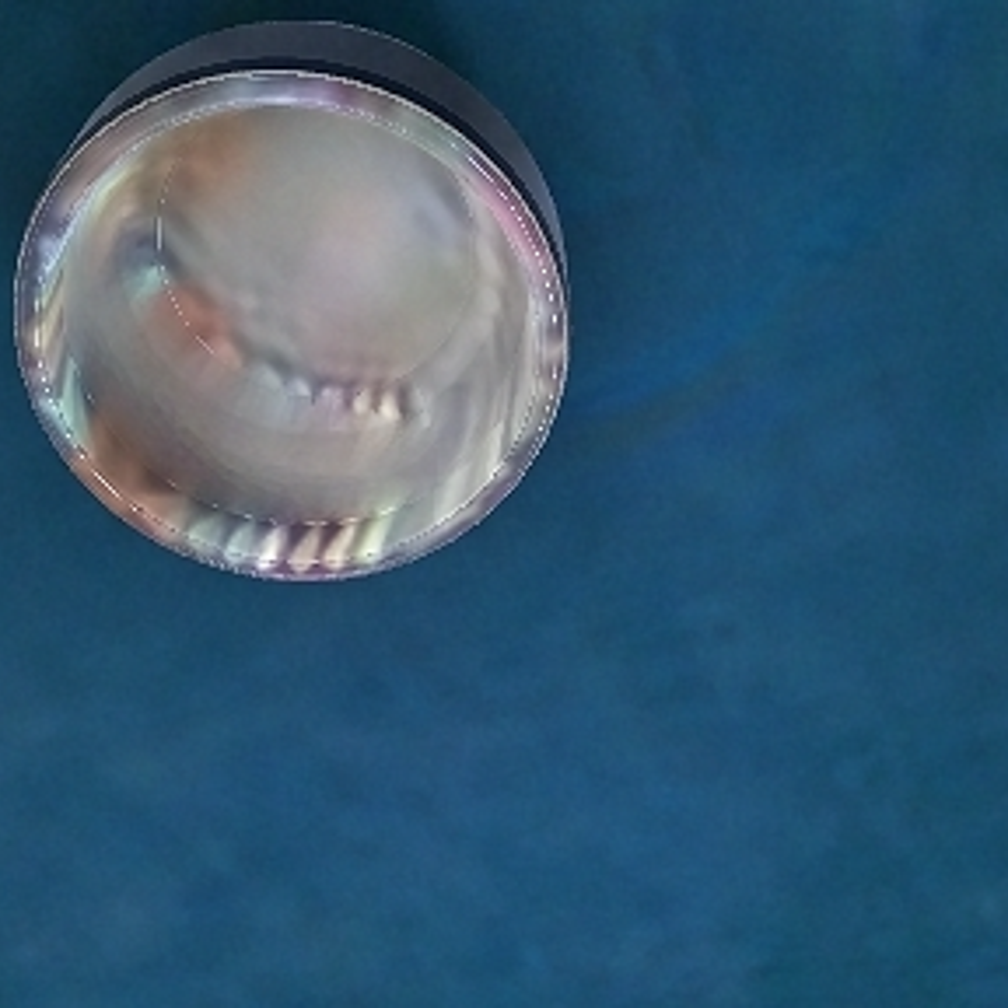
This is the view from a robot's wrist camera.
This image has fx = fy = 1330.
The range from the camera to the small cup @ (341, 274) is 17.5 cm.
The width of the small cup @ (341, 274) is 6.0 cm.
